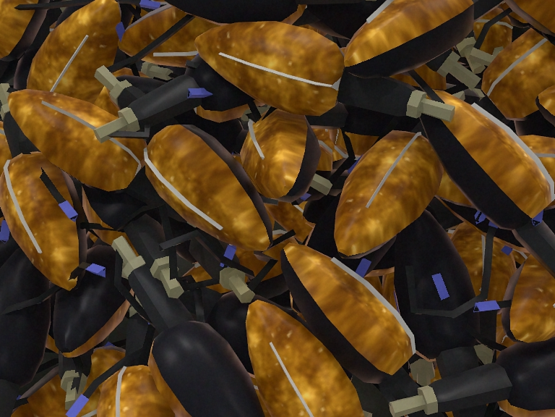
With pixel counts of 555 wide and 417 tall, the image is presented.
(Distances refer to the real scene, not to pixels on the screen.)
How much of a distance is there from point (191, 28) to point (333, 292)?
162mm

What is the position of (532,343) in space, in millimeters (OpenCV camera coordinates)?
(121, 64, 453)

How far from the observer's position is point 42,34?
2.134 ft

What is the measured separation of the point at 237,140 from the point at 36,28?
8.26 inches

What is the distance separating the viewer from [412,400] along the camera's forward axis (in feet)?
1.44

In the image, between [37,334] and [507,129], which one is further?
[37,334]

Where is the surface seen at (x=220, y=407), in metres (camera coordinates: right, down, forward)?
(-0.026, 0.089, 0.430)

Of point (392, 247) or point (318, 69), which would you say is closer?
point (318, 69)

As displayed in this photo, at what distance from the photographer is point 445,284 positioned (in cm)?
45.9

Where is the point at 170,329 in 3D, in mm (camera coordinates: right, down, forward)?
(-50, 57, 449)

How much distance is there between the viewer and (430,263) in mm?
464

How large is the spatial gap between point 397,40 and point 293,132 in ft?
0.21

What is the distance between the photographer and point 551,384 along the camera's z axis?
1.429 ft

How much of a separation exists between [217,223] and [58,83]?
0.440 ft

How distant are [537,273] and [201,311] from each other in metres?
0.16

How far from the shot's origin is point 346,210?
44.1cm

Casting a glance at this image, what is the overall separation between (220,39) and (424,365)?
0.20m

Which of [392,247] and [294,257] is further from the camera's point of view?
[392,247]

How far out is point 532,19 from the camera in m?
0.47

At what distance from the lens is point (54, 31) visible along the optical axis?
20.63 inches

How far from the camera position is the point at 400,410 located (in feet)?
1.43
